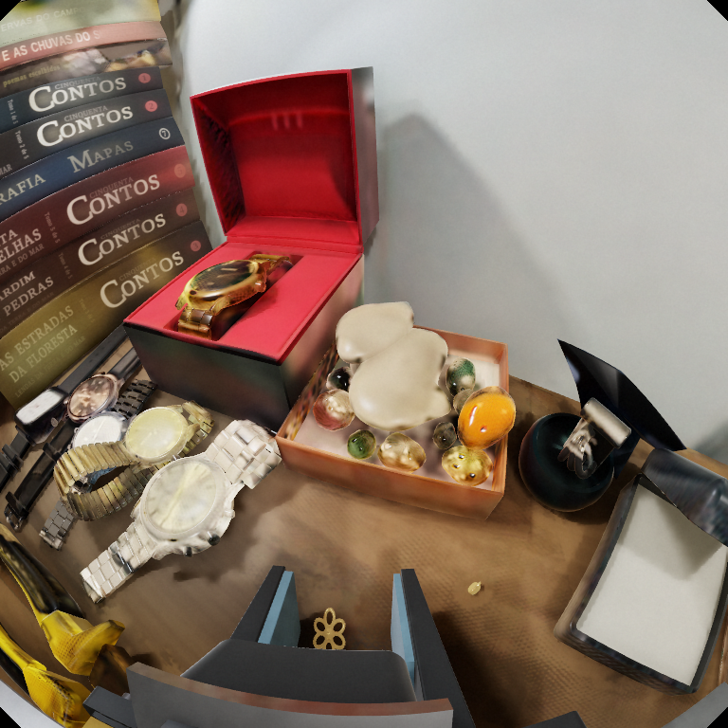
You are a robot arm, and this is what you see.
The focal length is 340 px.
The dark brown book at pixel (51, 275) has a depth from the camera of 170 millimeters.
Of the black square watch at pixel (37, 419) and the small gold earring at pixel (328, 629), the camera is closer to the small gold earring.
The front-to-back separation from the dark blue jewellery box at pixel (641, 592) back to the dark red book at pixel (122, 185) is 118 millimeters.
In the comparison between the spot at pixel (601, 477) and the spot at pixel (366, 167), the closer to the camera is the spot at pixel (601, 477).
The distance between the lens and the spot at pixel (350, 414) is 149 millimeters.
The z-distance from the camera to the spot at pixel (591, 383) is 137 millimeters.
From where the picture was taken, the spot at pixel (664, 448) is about 108 millimeters away.
